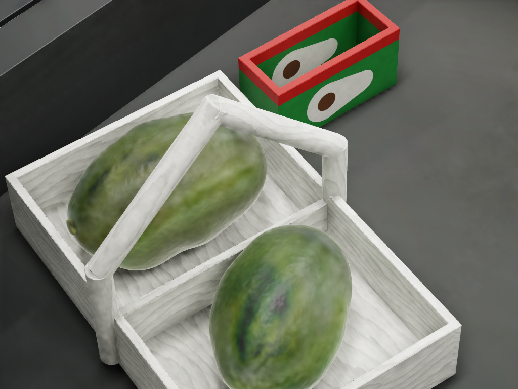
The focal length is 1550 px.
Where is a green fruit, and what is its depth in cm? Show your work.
Position in the image: (296, 304)
Opposite edges: (211, 306), (349, 306)
Size in the image = 349 - 211 = 138 px
True size ≈ 5.8 cm
Depth = focal length · true size / size in the image = 1550 · 5.8 / 138 = 65.1 cm
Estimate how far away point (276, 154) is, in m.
0.713
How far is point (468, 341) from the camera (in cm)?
67.5
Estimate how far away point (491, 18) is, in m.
0.807
